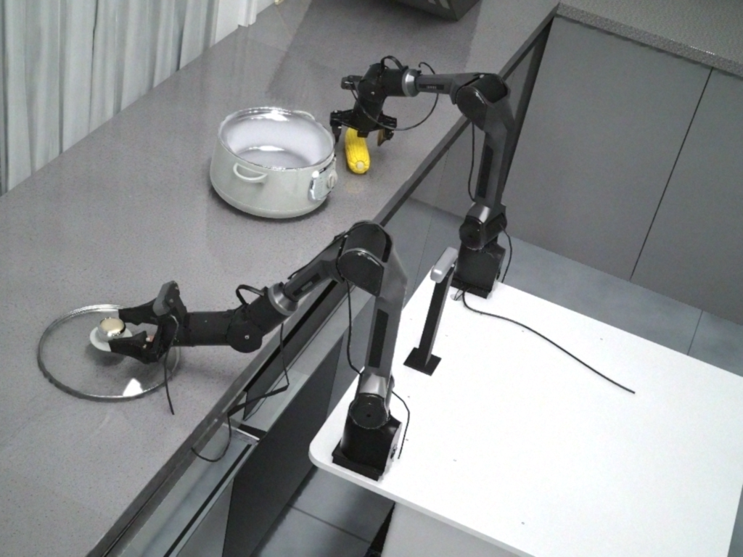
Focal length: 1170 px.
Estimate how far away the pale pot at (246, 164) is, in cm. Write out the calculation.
Physical size ≈ 24.6 cm
Opposite edges: (212, 155), (335, 169)
Size in the image = sqrt((335 - 212)^2 + (169 - 155)^2) = 124 px
Distance = focal length * physical size / size in the image = 1170 * 24.6 / 124 = 232.1 cm
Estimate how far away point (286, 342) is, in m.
2.268
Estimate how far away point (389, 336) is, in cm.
184.2
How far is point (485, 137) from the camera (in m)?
2.272
